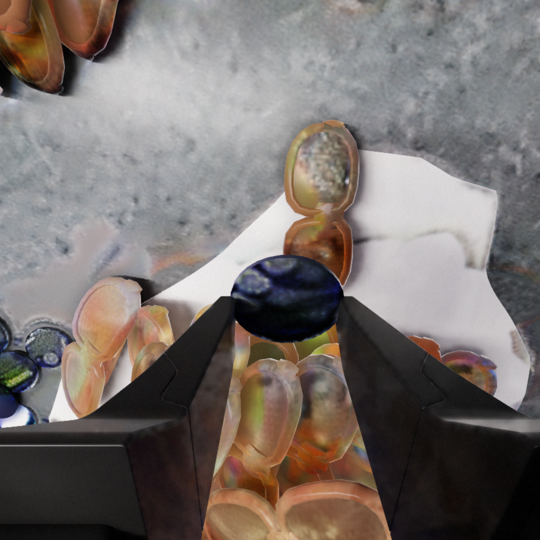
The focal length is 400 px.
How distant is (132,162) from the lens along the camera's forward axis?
0.765 feet

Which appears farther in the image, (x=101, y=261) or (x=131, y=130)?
(x=101, y=261)

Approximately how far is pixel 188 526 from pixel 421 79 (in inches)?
9.24

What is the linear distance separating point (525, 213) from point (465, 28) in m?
0.115

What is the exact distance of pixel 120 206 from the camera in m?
0.243

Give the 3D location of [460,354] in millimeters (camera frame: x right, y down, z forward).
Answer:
(126, 56, 270)

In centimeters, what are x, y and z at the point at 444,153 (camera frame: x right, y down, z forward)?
(10.3, -6.9, 23.7)

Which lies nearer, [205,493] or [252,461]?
[205,493]

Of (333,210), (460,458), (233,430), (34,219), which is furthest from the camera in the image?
(34,219)

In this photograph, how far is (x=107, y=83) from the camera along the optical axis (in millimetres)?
218

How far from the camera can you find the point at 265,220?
24.7cm

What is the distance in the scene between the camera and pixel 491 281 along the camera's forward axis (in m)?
0.267

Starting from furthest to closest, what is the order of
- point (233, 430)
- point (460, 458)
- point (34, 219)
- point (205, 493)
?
point (34, 219) > point (233, 430) > point (205, 493) > point (460, 458)

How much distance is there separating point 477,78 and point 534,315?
0.161 meters

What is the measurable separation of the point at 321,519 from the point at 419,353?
0.130 m

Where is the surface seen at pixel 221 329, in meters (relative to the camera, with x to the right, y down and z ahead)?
(-0.012, 0.014, 0.096)

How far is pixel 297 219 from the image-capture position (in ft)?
0.810

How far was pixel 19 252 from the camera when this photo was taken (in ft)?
0.824

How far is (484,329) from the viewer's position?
0.913 feet

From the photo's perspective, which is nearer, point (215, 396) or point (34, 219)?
point (215, 396)

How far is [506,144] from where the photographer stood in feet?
0.774

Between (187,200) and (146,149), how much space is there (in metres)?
0.038

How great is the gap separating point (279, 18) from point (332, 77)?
4.2 centimetres
